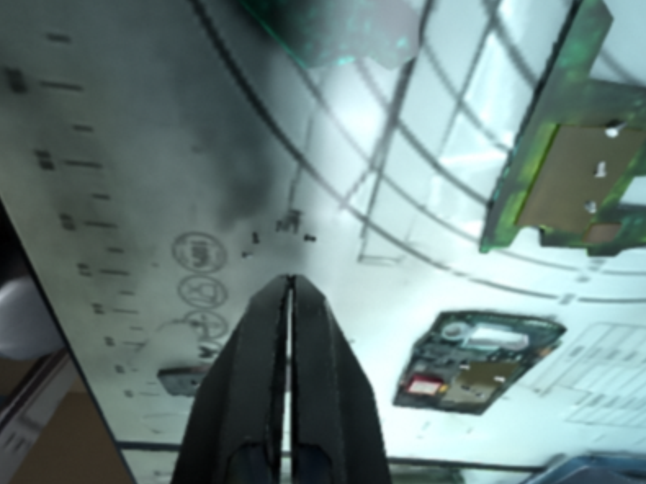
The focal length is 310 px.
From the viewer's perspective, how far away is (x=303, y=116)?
0.079m

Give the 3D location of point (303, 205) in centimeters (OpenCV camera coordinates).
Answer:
(-0.6, -1.1, 9.4)

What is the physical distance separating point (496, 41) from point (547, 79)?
15 millimetres

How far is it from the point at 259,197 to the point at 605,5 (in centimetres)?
8.7

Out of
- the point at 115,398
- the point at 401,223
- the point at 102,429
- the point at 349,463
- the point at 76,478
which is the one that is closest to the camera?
the point at 349,463

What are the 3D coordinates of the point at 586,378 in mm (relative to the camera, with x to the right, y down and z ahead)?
(121, 63, 155)

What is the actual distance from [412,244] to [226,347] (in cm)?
6.6

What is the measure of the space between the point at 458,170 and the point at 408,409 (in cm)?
13.1

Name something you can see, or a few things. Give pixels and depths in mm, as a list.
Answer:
- green motherboard [579, 141]: 83 mm

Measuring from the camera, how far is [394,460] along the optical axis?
20.3 cm

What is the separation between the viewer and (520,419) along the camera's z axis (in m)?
0.176

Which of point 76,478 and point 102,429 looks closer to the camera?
point 76,478

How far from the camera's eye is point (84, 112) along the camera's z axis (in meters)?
0.075

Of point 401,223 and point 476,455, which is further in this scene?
point 476,455

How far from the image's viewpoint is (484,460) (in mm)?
205

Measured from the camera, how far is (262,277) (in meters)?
0.109

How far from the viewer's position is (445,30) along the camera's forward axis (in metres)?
0.071

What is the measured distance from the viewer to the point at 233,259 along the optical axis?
0.341ft
